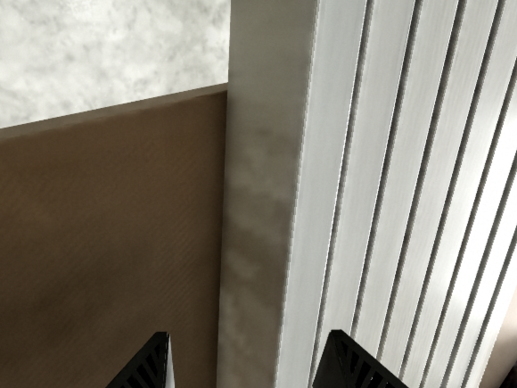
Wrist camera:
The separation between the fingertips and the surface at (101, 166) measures 0.083 meters.
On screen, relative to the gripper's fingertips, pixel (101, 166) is higher.
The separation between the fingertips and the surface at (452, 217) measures 0.132 meters.
